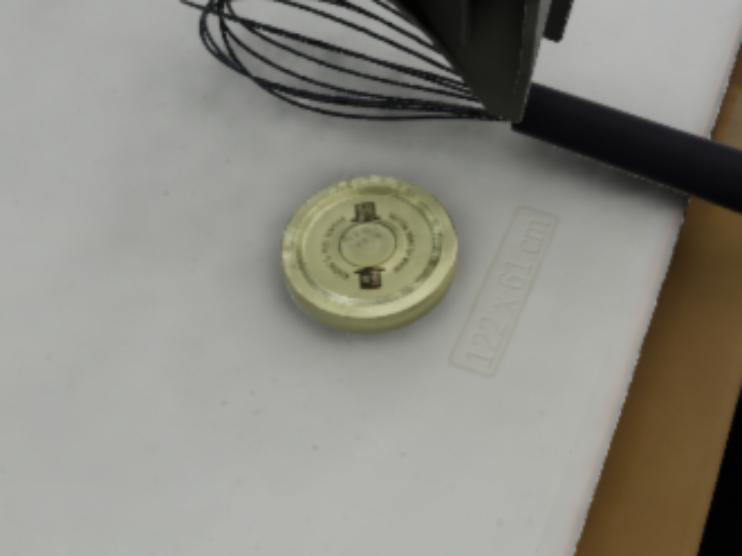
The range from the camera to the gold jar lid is 0.37 m.
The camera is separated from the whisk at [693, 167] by 0.39 m.
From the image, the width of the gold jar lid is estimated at 0.06 m.
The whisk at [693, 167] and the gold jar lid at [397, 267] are 0.12 m apart.
